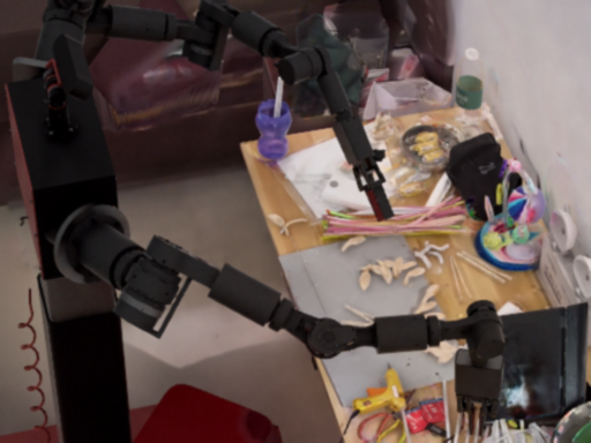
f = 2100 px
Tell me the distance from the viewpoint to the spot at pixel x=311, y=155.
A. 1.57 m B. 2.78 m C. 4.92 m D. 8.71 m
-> C.
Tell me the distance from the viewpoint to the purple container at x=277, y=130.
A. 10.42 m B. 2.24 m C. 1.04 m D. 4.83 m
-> D.
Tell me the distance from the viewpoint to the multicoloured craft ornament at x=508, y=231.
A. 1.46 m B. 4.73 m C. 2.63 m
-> B.
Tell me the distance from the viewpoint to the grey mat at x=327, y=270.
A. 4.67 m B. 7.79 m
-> A.
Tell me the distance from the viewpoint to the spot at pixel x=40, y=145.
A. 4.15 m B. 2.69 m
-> A.
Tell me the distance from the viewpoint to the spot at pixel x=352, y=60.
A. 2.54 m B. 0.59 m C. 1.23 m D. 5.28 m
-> D.
